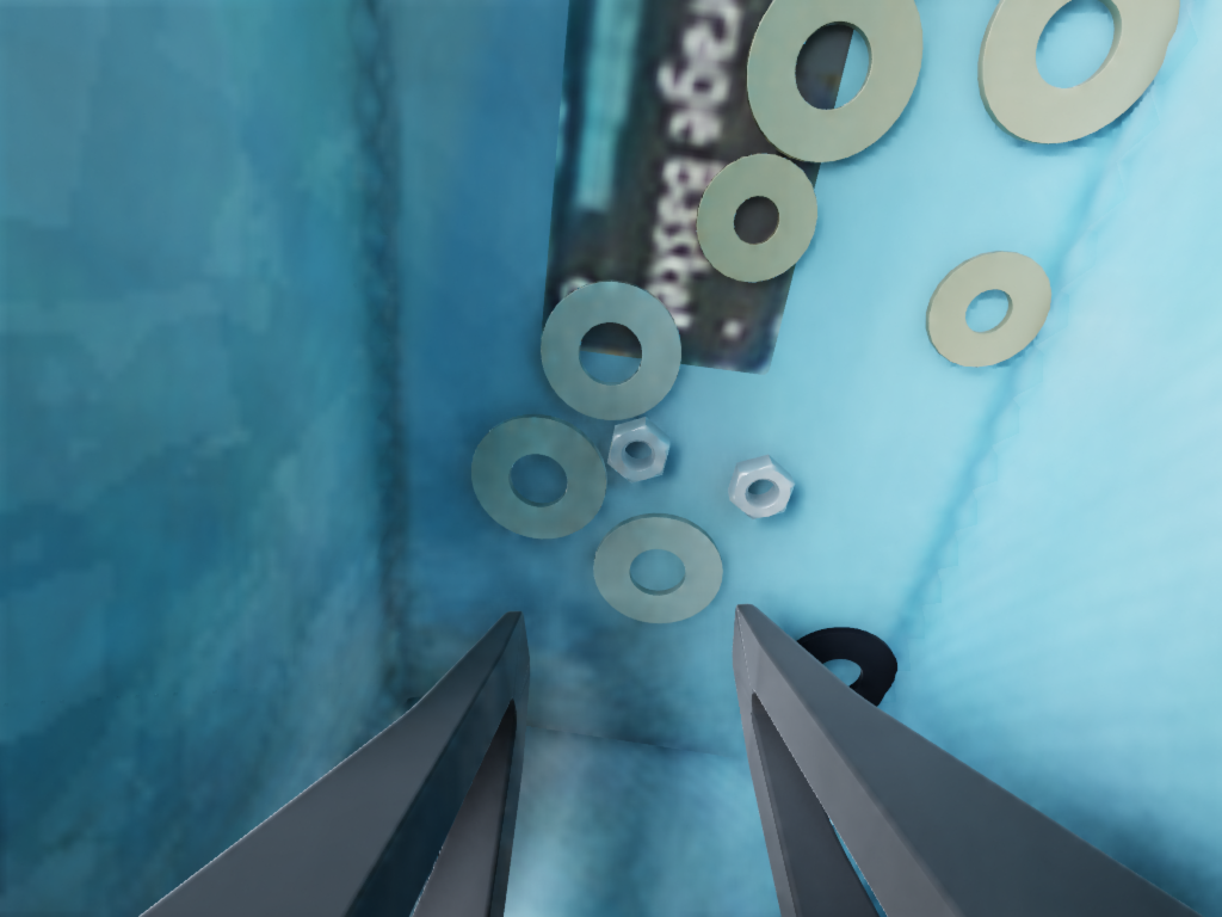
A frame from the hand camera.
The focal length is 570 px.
The grey-green washer @ (631, 400) is roughly 0.023 metres across.
In reality, the small nut @ (746, 469) is 0.011 metres wide.
The real width of the small olive washer @ (798, 214) is roughly 0.018 metres.
From the small olive washer @ (798, 214) to the small nut @ (746, 469) it is 0.041 metres.
